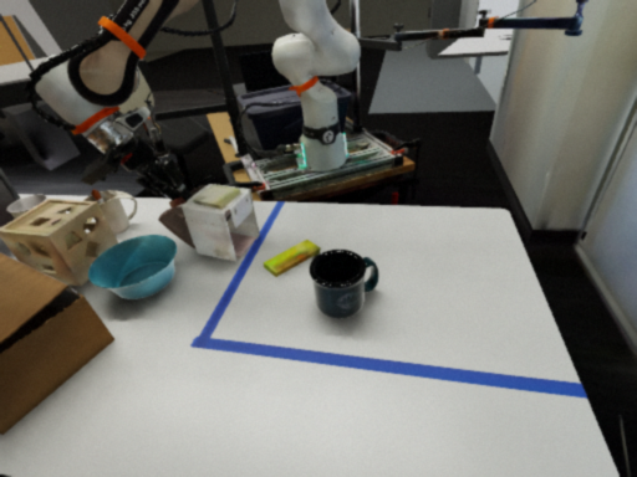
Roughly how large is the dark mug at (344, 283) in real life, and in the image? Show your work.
Physical span ≈ 12.8 cm
Edges: (344, 249), (344, 317)
Span in the image = 317 − 249 = 68 px
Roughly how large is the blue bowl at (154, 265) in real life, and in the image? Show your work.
Physical span ≈ 17.4 cm
Edges: (91, 267), (173, 267)
Span in the image = 173 − 91 = 82 px
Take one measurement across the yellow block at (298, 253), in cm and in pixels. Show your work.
Physical span ≈ 13.2 cm
Edges: (268, 270), (316, 244)
Span in the image = √((316 − 268)² + (270 − 244)²) = 55 px
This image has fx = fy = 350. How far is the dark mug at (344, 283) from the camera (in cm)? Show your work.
Depth = focal length × physical span ÷ span in the image = 350 × 12.8 ÷ 68 = 65.9 cm
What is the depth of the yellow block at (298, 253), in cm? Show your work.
Depth = focal length × physical span ÷ span in the image = 350 × 13.2 ÷ 55 = 84.0 cm
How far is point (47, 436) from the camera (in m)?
0.53
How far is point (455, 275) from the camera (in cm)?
73.5
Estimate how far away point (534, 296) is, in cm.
67.1
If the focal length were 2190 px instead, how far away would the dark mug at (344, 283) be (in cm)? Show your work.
Depth = focal length × physical span ÷ span in the image = 2190 × 12.8 ÷ 68 = 412.2 cm
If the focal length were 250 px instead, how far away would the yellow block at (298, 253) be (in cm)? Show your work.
Depth = focal length × physical span ÷ span in the image = 250 × 13.2 ÷ 55 = 60.0 cm
